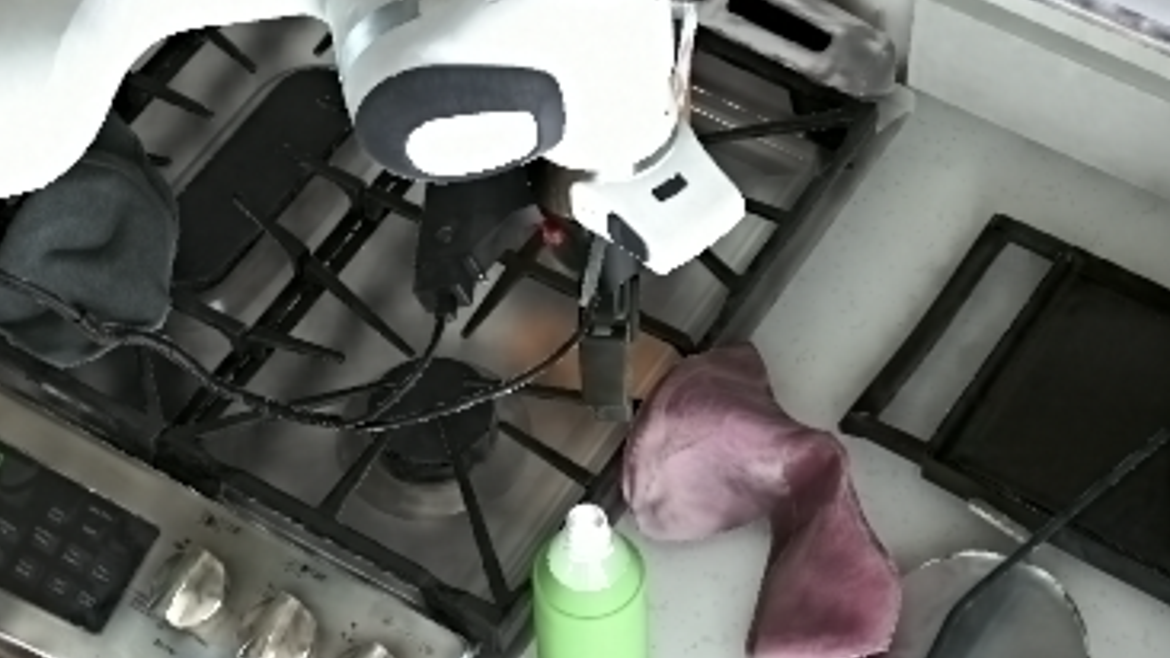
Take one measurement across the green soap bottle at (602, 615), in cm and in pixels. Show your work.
Real span: about 7.1 cm
Edge pixels: (534, 619), (648, 613)
Apparent span = sqrt((648 - 534)^2 + (619 - 613)^2) = 114 px
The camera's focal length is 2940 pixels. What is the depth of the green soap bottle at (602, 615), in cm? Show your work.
Distance = focal length * real span / apparent span = 2940 * 7.1 / 114 = 183.1 cm
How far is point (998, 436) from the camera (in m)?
2.015
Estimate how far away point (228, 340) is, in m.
2.133
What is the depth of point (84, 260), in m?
2.046
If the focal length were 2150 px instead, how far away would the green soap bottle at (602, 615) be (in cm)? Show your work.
Distance = focal length * real span / apparent span = 2150 * 7.1 / 114 = 133.9 cm
